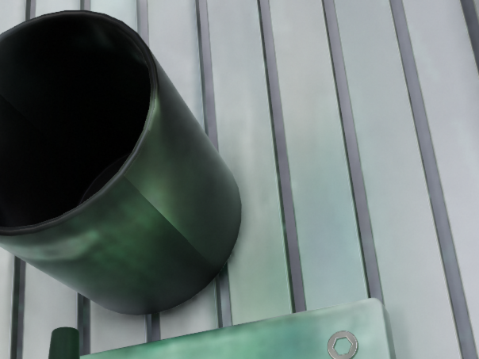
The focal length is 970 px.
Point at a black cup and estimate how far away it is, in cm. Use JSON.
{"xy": [61, 124], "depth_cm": 39.8}
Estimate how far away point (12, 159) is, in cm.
38.3
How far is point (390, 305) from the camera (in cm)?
37.0
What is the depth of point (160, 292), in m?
0.377
